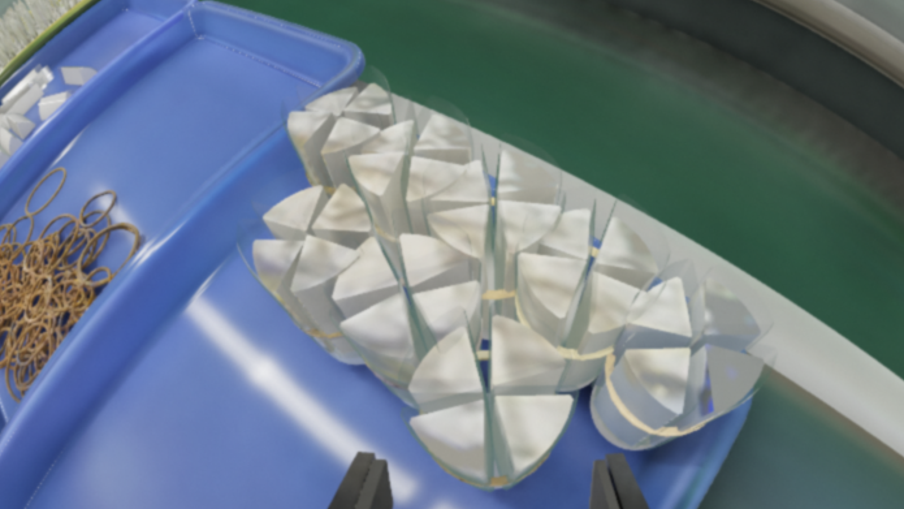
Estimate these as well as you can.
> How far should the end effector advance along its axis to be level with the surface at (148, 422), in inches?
2.6 inches
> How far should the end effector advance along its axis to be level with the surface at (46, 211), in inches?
6.4 inches
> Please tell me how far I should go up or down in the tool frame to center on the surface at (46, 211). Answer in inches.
Up: 2.4 inches
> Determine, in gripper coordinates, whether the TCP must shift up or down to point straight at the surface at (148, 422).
Down
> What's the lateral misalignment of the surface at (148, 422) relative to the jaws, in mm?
Left: 160 millimeters
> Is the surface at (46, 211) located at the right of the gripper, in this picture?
No
